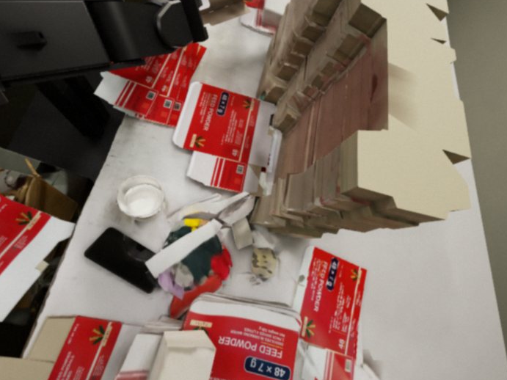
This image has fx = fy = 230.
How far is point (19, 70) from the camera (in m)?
0.23
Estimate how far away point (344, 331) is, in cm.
61.9
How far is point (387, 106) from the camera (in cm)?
32.3
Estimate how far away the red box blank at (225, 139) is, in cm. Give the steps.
Physical size ≈ 25.9 cm
Endpoints: (179, 129), (269, 149)
Size in pixels = √((269 − 179)² + (149 − 129)²) = 92 px
Depth = focal length × physical size ÷ size in pixels = 230 × 25.9 ÷ 92 = 64.8 cm
